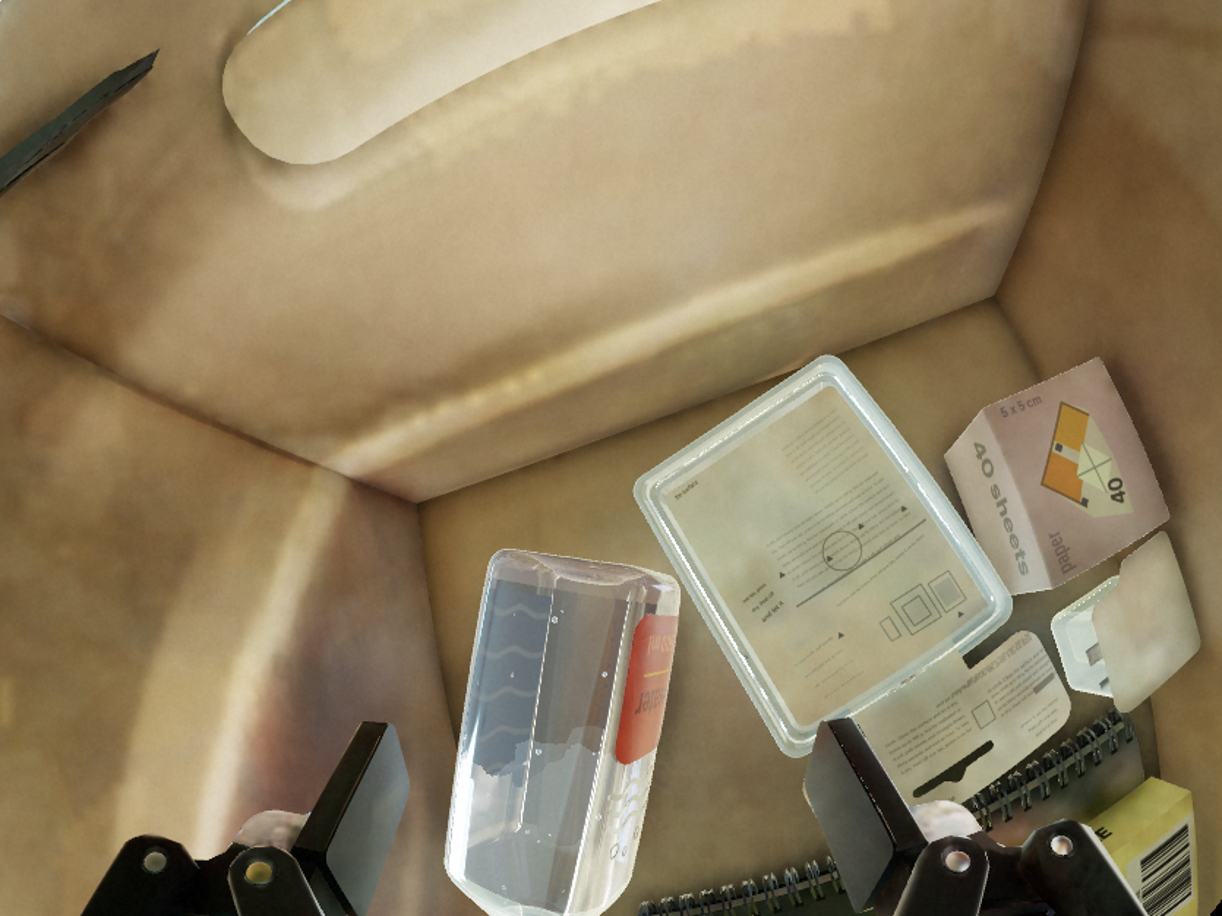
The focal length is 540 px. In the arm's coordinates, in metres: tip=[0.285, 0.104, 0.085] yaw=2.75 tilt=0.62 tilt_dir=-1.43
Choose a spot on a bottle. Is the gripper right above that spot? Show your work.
Bottle: pixel (590, 717)
Where the gripper would land: (688, 680)
Offset right in the picture: about -0.018 m
Offset up in the picture: about -0.006 m
Picture right, in the arm's axes = (cos(yaw), sin(yaw)) = (cos(2.75), sin(2.75)) = (-0.924, 0.382)
Picture up, in the arm's axes = (-sin(yaw), cos(yaw)) = (-0.382, -0.924)
Move = offset right * picture right + offset up * picture up = -0.018 * (-0.924, 0.382) + (-0.006) * (-0.382, -0.924) = (0.019, -0.001) m
Goal = tip + move = (0.285, 0.104) + (0.019, -0.001) = (0.304, 0.103) m
Length of the move = sqrt(0.019^2 + (-0.001)^2) = 0.019 m
Lined up (within 0.02 m)? 0.019 < 0.02, so yes
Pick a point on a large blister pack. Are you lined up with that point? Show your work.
Large blister pack: pixel (827, 580)
Where the gripper would land: (688, 680)
Offset right in the picture: about 0.054 m
Offset up in the picture: about 0.034 m
Picture right, in the arm's axes = (cos(yaw), sin(yaw)) = (cos(2.75), sin(2.75)) = (-0.924, 0.382)
Picture up, in the arm's axes = (-sin(yaw), cos(yaw)) = (-0.382, -0.924)
Move = offset right * picture right + offset up * picture up = 0.054 * (-0.924, 0.382) + 0.034 * (-0.382, -0.924) = (-0.063, -0.011) m
Goal = tip + move = (0.285, 0.104) + (-0.063, -0.011) = (0.222, 0.093) m
Length of the move = sqrt((-0.063)^2 + (-0.011)^2) = 0.064 m
Lined up (within 0.02 m)? 0.064 >= 0.02, so no
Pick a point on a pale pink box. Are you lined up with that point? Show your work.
Pale pink box: pixel (1077, 496)
Where the gripper would land: (688, 680)
Offset right in the picture: about 0.138 m
Offset up in the picture: about 0.046 m
Picture right, in the arm's axes = (cos(yaw), sin(yaw)) = (cos(2.75), sin(2.75)) = (-0.924, 0.382)
Picture up, in the arm's axes = (-sin(yaw), cos(yaw)) = (-0.382, -0.924)
Move = offset right * picture right + offset up * picture up = 0.138 * (-0.924, 0.382) + 0.046 * (-0.382, -0.924) = (-0.145, 0.010) m
Goal = tip + move = (0.285, 0.104) + (-0.145, 0.010) = (0.140, 0.114) m
Length of the move = sqrt((-0.145)^2 + 0.010^2) = 0.145 m
Lined up (within 0.02 m)? 0.145 >= 0.02, so no
